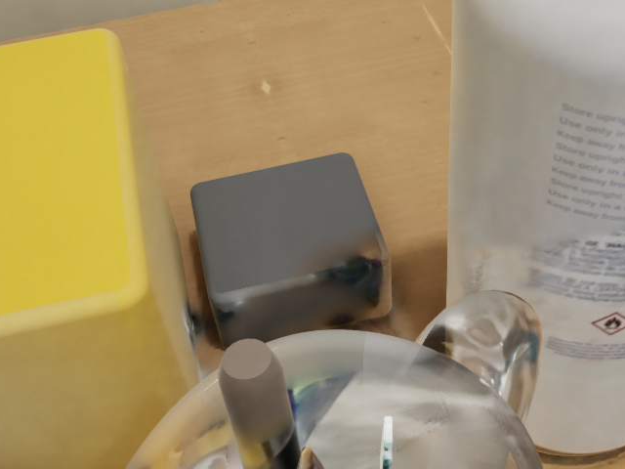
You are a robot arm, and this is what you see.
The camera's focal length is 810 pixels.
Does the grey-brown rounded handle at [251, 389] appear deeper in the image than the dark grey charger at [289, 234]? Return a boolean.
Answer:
False
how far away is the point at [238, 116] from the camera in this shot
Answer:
0.403 m
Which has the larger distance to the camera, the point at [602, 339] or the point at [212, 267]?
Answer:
The point at [212, 267]
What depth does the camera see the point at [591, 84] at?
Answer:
0.151 m
